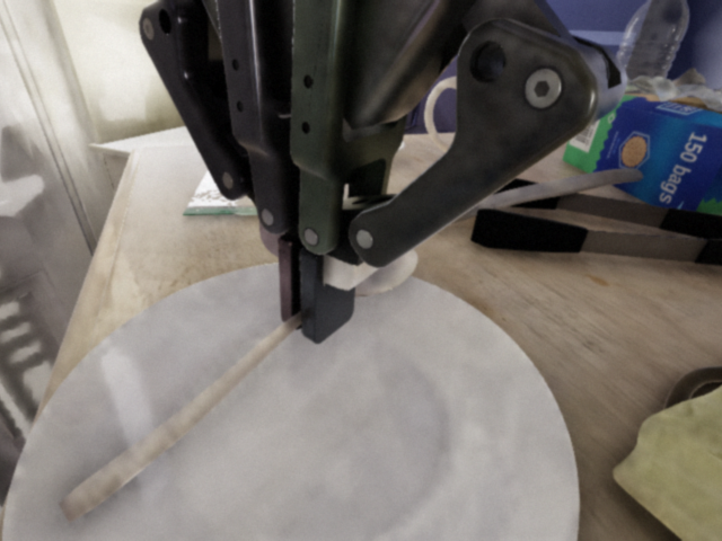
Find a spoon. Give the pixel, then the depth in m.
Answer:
(187, 418), 0.102 m

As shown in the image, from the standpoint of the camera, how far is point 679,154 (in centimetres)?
32.9

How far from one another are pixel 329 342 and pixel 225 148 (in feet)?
0.309

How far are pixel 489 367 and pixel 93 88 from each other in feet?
2.858

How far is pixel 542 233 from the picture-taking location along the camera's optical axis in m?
0.254

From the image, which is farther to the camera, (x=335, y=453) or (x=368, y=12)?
(x=335, y=453)

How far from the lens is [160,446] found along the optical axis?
0.312 ft

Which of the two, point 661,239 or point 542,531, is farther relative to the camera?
point 661,239

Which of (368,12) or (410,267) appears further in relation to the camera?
(410,267)

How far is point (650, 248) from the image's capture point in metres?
0.252

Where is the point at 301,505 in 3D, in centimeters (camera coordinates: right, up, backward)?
(-1.7, -6.9, -11.0)

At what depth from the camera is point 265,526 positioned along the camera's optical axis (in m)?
0.104

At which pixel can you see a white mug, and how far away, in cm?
(431, 98), 42.1 cm

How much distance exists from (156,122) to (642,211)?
91.6 centimetres

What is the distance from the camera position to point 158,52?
0.359 feet

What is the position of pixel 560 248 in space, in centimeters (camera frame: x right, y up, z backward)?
(13.5, 1.5, -25.7)

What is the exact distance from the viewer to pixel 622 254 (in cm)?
25.5

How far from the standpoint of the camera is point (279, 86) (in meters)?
0.091
